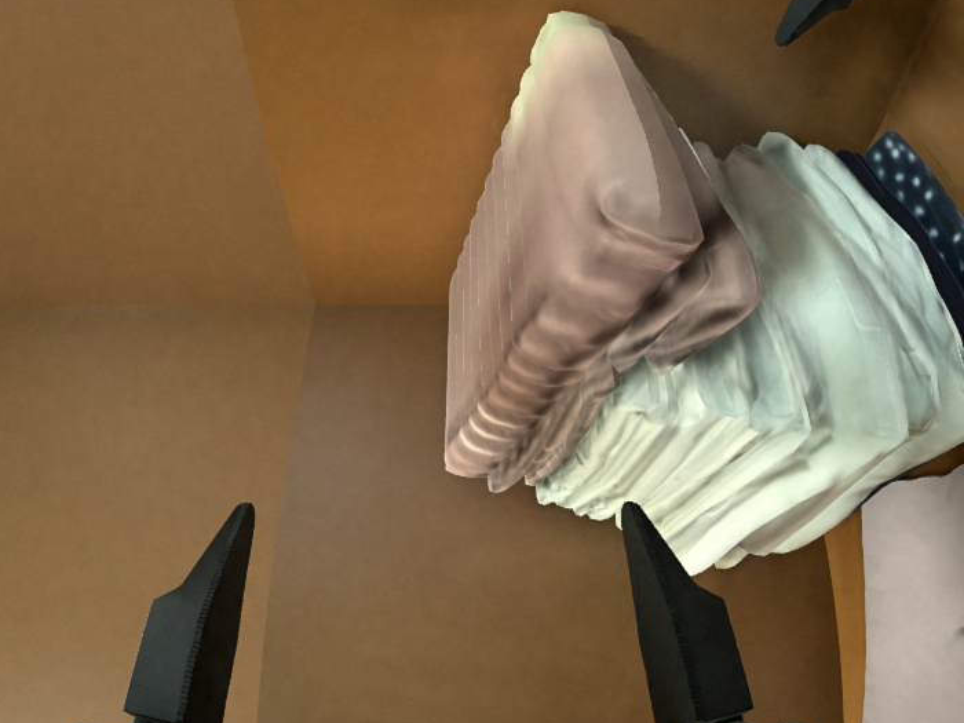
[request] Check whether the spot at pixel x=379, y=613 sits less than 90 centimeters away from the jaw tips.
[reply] Yes
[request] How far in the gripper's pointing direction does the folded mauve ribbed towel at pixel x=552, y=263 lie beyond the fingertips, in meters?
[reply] 0.15 meters ahead.
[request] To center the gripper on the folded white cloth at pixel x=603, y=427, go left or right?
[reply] That's right.
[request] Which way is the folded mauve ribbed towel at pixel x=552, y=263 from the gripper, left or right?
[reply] Right for the folded mauve ribbed towel at pixel x=552, y=263.
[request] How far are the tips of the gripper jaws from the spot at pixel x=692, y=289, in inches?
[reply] Approximately 7 inches.
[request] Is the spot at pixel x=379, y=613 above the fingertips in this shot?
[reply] No.
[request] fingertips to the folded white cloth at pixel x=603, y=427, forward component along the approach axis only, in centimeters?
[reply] Approx. 15 centimeters.
